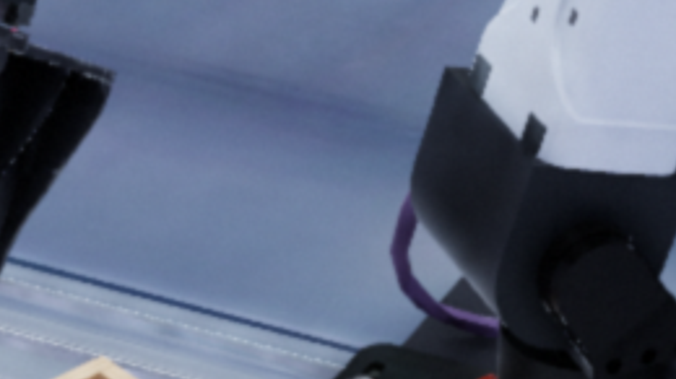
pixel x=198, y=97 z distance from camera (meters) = 1.93
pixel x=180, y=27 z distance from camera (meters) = 1.97
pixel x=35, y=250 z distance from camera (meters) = 1.84
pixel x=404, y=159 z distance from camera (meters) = 1.89
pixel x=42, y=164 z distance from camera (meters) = 1.46
